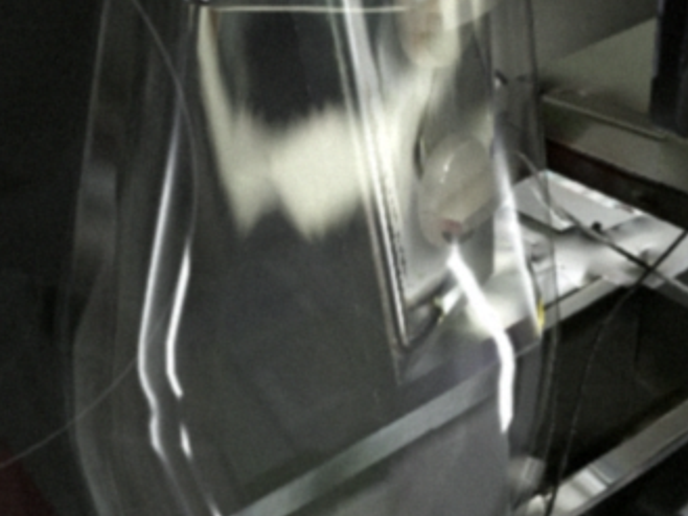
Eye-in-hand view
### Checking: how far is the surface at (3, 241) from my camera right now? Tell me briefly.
About 218 millimeters from the camera.

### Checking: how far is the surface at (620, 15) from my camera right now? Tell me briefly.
About 1595 millimeters from the camera.

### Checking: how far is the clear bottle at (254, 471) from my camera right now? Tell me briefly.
About 95 millimeters from the camera.

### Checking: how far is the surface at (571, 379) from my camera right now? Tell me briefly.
About 914 millimeters from the camera.

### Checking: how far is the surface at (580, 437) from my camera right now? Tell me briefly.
About 836 millimeters from the camera.

